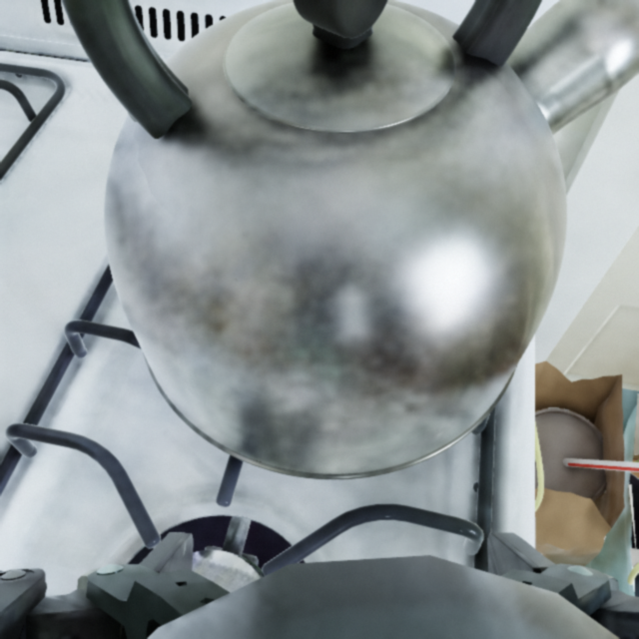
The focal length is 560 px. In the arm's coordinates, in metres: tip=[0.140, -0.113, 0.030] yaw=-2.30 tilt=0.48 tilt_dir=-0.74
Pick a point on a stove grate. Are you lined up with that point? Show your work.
Stove grate: pixel (112, 465)
Spot straight below the gripper: (332, 595)
Offset right in the picture ≈ -0.094 m
Offset up in the picture ≈ 0.044 m
Picture right, in the arm's axes = (cos(yaw), sin(yaw)) = (cos(-2.30), sin(-2.30)) = (-0.666, -0.746)
Picture up, in the arm's axes = (-sin(yaw), cos(yaw)) = (0.746, -0.666)
Move = offset right · picture right + offset up · picture up = -0.094 · (-0.666, -0.746) + 0.044 · (0.746, -0.666) = (0.095, 0.041) m
Target = tip + move = (0.140, -0.113) + (0.095, 0.041) = (0.235, -0.072) m
Length of the move = √(0.095² + 0.041²) = 0.103 m
Lined up (within 0.02 m)? 0.103 ≥ 0.02, so no
